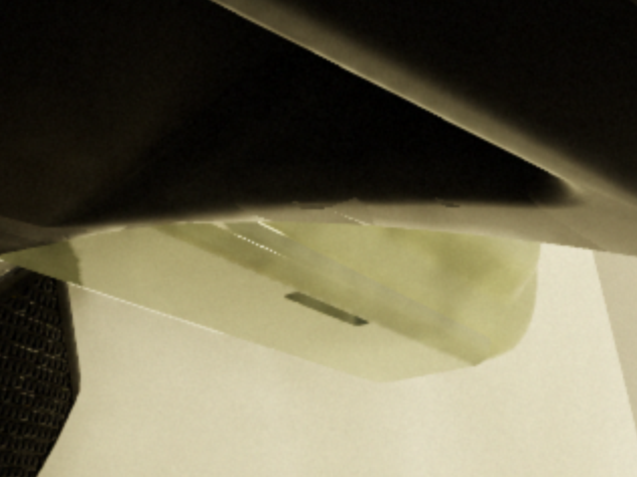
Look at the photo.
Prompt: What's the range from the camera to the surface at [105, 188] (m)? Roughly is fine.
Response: ~0.07m.

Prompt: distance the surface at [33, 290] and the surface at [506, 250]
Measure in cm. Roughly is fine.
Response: ~7cm.

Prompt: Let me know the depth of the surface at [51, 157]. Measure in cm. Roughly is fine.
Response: ~6cm.

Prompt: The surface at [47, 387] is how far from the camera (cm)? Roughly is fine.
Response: ~12cm.

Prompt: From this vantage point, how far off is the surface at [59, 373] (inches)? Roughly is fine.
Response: ~5in.

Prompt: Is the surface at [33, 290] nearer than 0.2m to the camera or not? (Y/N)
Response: Y.

